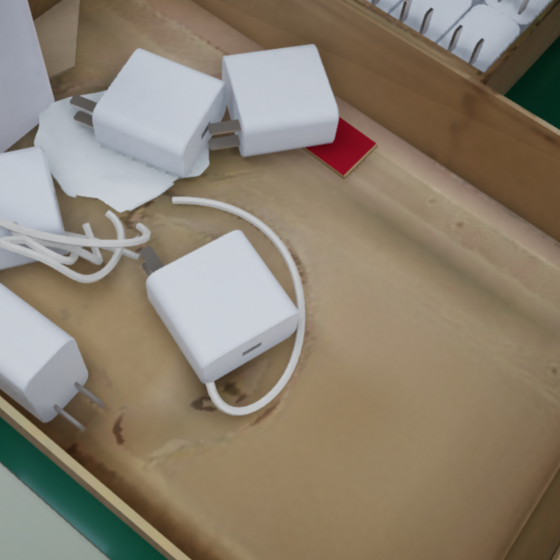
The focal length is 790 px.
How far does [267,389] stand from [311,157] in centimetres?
13.1

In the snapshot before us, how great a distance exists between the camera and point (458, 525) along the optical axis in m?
0.34

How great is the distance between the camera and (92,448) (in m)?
0.34

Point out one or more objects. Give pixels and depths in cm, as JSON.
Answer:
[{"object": "white charger", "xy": [149, 121], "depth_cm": 38.3}, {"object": "white charging accessory", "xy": [213, 394], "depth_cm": 34.5}]

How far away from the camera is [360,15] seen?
1.262 feet

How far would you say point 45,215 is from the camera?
0.36 metres

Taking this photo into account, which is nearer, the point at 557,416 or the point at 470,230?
the point at 557,416

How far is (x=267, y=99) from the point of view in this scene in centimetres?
39.5

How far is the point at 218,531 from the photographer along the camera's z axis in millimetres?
330

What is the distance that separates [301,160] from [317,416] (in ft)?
0.46

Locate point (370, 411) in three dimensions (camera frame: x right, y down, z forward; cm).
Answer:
(4.1, 5.9, 35.8)

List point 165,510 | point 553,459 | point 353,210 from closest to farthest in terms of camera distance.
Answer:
point 165,510, point 553,459, point 353,210

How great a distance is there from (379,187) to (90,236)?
5.89 inches

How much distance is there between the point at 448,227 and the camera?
40.6 centimetres

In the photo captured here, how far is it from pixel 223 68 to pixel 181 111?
0.04 m

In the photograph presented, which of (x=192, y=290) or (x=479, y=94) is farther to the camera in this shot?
(x=479, y=94)

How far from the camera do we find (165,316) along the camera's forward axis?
35.0cm

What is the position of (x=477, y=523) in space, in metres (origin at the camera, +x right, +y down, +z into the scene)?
(0.084, 0.104, 0.339)
